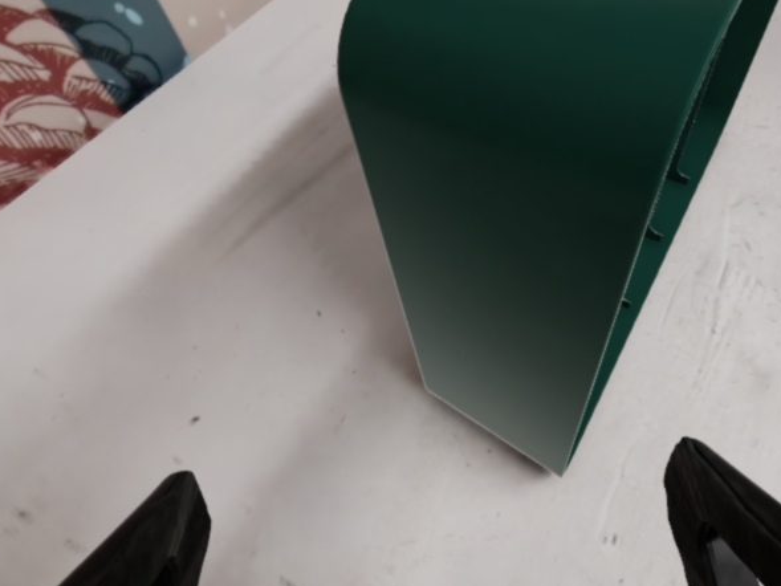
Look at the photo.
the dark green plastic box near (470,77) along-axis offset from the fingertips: 2.3 in.
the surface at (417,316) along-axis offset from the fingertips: 4.3 in.
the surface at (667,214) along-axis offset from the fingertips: 10.3 in.
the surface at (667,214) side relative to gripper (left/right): Right.
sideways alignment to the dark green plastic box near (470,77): Right 0.4 in.
